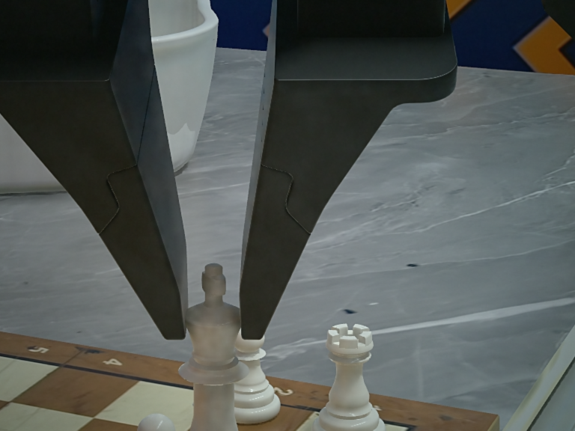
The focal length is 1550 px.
In camera coordinates, point x=108, y=378 has a depth of 42 cm.
In camera coordinates, point x=22, y=178 has a depth of 63 cm.
In camera coordinates, point x=329, y=19 has a depth of 25 cm.
In camera coordinates, point x=414, y=144 has a depth of 71 cm.
In camera coordinates, point x=371, y=119 has a depth of 25 cm.
